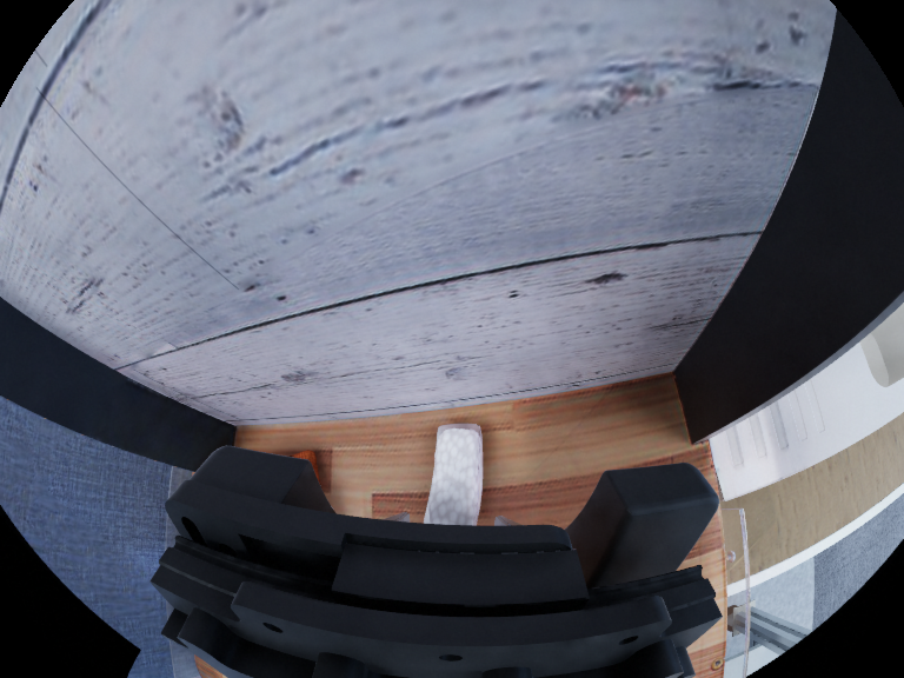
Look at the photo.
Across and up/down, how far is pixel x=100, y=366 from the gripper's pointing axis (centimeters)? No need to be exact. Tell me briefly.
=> Shift 22 cm to the left and 7 cm up.
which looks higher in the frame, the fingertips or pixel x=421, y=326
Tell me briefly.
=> Pixel x=421, y=326 is higher in the frame.
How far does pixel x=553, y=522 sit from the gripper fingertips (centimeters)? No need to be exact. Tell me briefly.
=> The distance from the fingertips to pixel x=553, y=522 is 6 cm.
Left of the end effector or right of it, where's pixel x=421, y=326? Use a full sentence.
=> The lateral correction needed for pixel x=421, y=326 is to the left.
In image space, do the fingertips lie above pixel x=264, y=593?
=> Yes.
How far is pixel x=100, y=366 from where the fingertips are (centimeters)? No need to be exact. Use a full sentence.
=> The straight-line distance between the gripper tips and pixel x=100, y=366 is 23 cm.
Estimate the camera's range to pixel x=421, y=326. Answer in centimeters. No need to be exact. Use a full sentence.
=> As far as I can tell, pixel x=421, y=326 is 12 cm from the camera.
